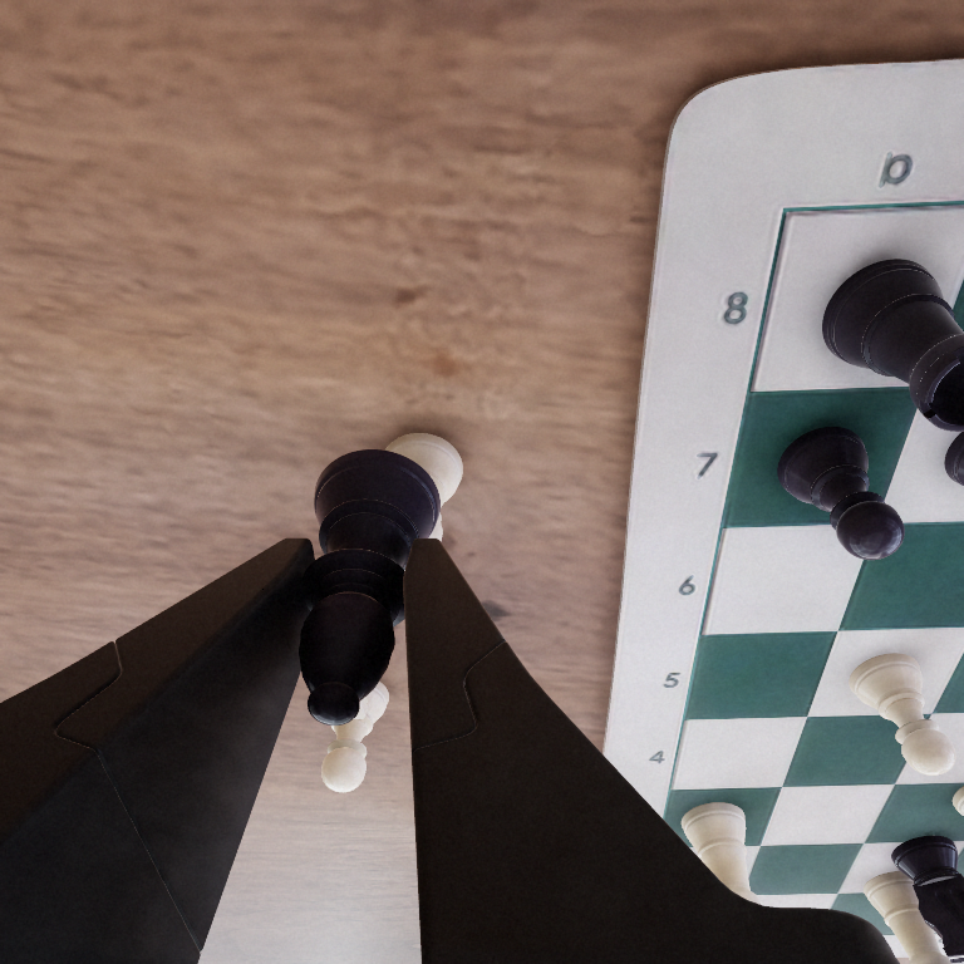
<question>How far apart sideways are the gripper tips and the white pawn at 891,680, and in what direction?
A) left 13.4 centimeters B) right 13.4 centimeters</question>
<answer>B) right 13.4 centimeters</answer>
<question>What's the forward offset of the white pawn at 891,680 from the fingertips along the tool axis?
A) 4.7 centimeters B) 6.6 centimeters</question>
<answer>A) 4.7 centimeters</answer>
